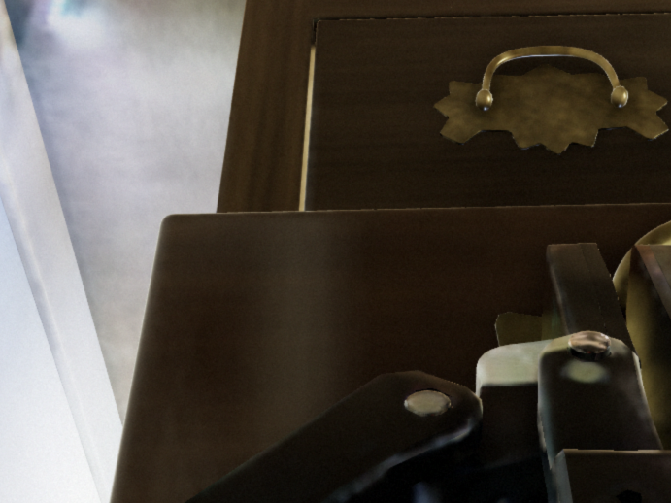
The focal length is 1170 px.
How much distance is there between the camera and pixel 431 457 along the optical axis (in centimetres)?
11.6

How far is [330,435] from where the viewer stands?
0.382 ft

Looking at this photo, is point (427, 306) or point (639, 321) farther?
point (427, 306)

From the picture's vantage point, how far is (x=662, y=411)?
0.147 m

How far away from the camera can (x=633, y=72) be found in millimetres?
537

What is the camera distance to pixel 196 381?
18.2cm

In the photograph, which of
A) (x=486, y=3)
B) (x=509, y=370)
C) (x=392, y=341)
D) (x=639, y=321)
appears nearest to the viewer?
(x=509, y=370)

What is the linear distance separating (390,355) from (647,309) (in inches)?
1.71

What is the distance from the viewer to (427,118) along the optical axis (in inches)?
20.61

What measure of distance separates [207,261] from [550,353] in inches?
3.32

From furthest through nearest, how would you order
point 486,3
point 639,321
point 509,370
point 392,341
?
point 486,3, point 392,341, point 639,321, point 509,370

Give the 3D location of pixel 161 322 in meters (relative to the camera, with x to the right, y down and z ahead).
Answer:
(-0.028, 0.011, 0.190)

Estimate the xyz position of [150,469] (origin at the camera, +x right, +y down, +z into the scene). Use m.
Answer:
(-0.026, 0.031, 0.172)

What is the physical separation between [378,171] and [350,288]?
0.314 metres

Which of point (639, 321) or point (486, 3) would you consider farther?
point (486, 3)

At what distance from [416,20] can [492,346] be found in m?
0.410

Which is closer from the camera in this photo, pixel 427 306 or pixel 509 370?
pixel 509 370

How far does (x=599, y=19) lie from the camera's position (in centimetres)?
56.5

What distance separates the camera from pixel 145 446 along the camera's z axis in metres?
0.174

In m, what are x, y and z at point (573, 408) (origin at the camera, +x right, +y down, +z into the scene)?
(0.024, 0.016, 0.118)

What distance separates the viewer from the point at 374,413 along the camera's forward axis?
0.394 feet

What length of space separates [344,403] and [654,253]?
61mm
